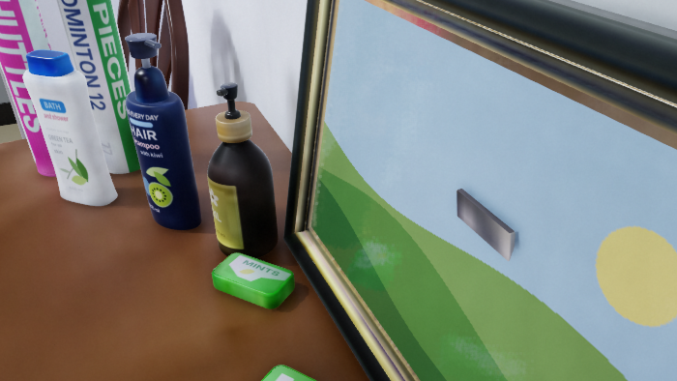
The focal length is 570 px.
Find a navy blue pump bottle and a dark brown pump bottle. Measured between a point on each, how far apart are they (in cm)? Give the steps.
Navy blue pump bottle: pixel (158, 140), depth ~ 66.6 cm
Dark brown pump bottle: pixel (243, 225), depth ~ 65.4 cm
Gap in the image plane ~ 14.3 cm
Depth gap = 66.6 - 65.4 = 1.2 cm
Total distance = sqrt(gap in the image plane**2 + depth gap**2) = sqrt(14.3**2 + 1.2**2) = 14.4 cm
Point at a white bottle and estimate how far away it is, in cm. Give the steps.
Pixel: (65, 119)
Opposite edges: (44, 49), (95, 205)
Apparent span = sqrt((95 - 44)**2 + (205 - 49)**2) = 164 px
Actual span ~ 21.1 cm
Distance = focal length * actual span / apparent span = 570 * 21.1 / 164 = 73.3 cm
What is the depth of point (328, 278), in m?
0.612
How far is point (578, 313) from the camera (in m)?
0.312
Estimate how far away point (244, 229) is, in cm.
65.7
